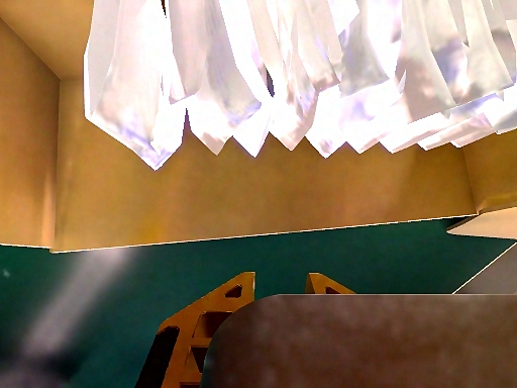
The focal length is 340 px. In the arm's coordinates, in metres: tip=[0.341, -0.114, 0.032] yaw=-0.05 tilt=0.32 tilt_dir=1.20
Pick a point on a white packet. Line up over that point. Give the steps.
White packet: at (207, 93)
Going straight down, the gripper lands at: (255, 172)
Gap right in the image ≈ -0.024 m
Gap up in the image ≈ 0.055 m
Image right, in the arm's axes = (cos(yaw), sin(yaw)) = (cos(-0.05), sin(-0.05)) = (0.999, -0.050)
Image up, in the arm's axes = (-sin(yaw), cos(yaw)) = (0.050, 0.999)
Move = gap right * image right + gap up * image up = -0.024 * (0.999, -0.050) + 0.055 * (0.050, 0.999) = (-0.021, 0.056) m
New position = tip + move = (0.341, -0.114) + (-0.021, 0.056) = (0.320, -0.058) m
Distance to move = sqrt((-0.021)^2 + 0.056^2) = 0.060 m
Lined up already (within 0.02 m)? 0.060 >= 0.02, so no
